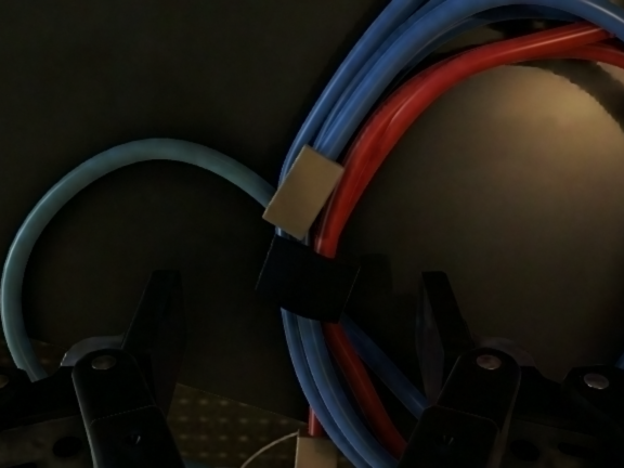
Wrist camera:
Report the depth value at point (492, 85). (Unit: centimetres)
19.9 centimetres

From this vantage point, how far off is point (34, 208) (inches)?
7.9 inches

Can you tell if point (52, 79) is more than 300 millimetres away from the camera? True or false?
False

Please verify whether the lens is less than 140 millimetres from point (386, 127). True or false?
False

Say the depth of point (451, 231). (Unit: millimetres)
205 millimetres

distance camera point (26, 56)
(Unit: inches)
7.8 inches

